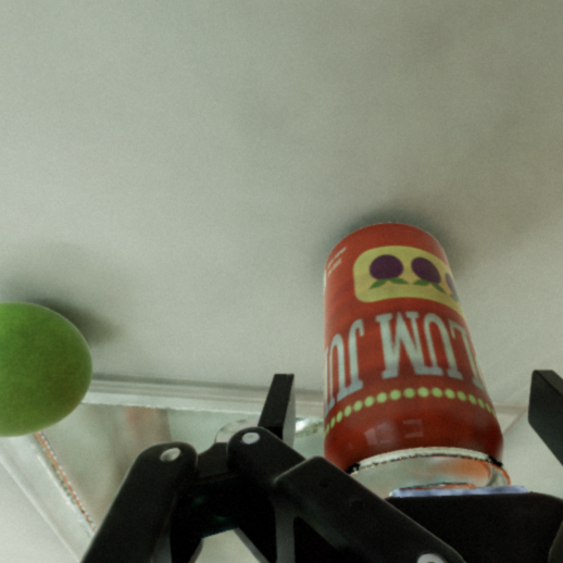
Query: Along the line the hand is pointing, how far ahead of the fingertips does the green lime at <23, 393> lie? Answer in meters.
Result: 0.014 meters
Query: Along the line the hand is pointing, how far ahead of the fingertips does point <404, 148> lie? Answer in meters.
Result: 0.016 meters
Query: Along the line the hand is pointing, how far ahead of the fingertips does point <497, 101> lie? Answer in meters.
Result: 0.007 meters
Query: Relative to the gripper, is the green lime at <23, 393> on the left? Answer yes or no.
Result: yes
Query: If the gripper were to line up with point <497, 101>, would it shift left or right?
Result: right
